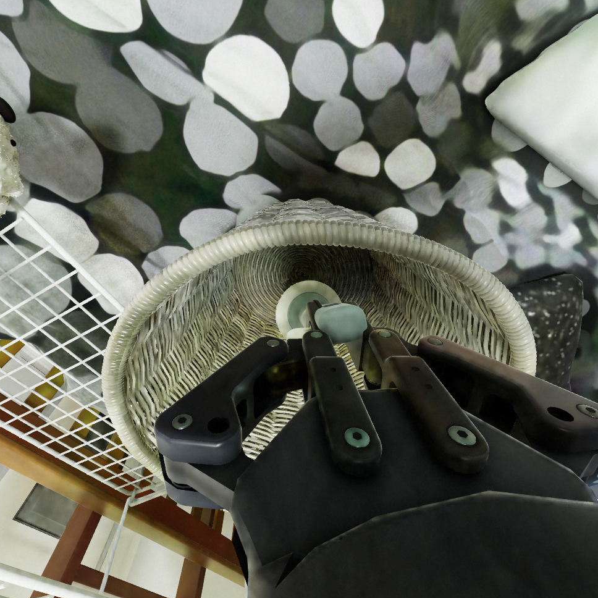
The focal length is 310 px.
(1) My fingers vs the white wire rack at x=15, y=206: how far apart, left to right?
Solution: That's 23 cm left.
(2) Advance the TCP 20 cm along its approach direction: would it remain short of the white wire rack? (Y/N)
Solution: N.
(3) Where is the white wire rack vertically relative to where my hand is pointing, in the wrist camera image?
Solution: 5 cm up in the tool frame.
